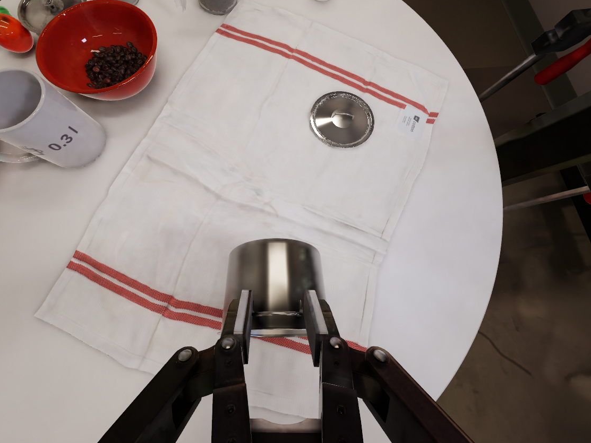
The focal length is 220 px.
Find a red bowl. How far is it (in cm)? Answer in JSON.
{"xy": [60, 50], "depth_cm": 32.7}
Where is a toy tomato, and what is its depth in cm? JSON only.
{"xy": [13, 35], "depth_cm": 33.5}
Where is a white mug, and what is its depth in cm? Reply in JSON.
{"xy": [61, 137], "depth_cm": 27.0}
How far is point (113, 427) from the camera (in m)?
0.075
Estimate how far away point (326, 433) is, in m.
0.070
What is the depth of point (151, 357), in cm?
26.7
